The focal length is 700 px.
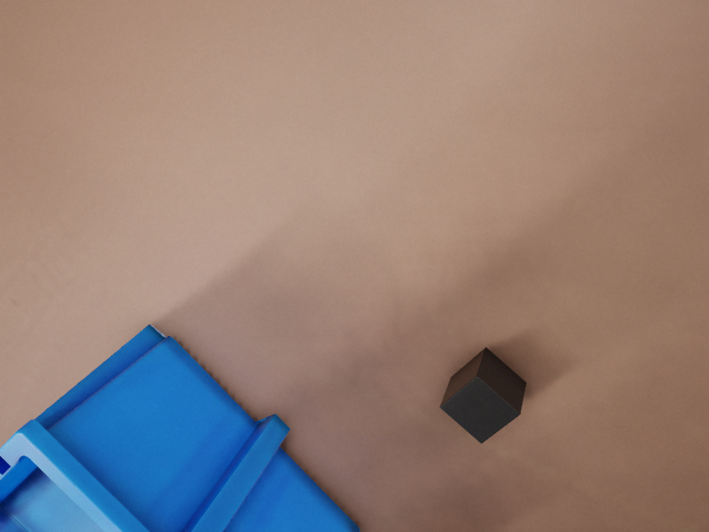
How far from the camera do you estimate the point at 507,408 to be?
42.2 centimetres

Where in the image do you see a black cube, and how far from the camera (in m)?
[483,397], 0.424 m

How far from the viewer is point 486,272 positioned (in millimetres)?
430

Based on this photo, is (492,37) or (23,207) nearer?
(492,37)

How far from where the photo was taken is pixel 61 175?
505 mm

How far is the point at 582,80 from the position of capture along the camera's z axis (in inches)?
14.49

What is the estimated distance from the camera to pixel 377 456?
516 millimetres

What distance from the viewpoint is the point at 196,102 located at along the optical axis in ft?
1.464

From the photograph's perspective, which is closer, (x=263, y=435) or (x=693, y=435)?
(x=693, y=435)

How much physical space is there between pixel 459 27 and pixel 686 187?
148mm

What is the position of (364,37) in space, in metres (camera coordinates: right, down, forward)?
(0.005, -0.129, 0.396)

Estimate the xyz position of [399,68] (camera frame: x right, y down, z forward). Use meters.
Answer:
(0.025, -0.111, 0.396)

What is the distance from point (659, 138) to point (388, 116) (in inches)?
5.80

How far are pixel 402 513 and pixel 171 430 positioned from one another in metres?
0.185

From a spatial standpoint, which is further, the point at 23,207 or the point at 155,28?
the point at 23,207

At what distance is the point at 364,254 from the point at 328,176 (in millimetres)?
55

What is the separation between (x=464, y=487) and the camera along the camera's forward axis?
50.2cm

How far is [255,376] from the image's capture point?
1.716ft
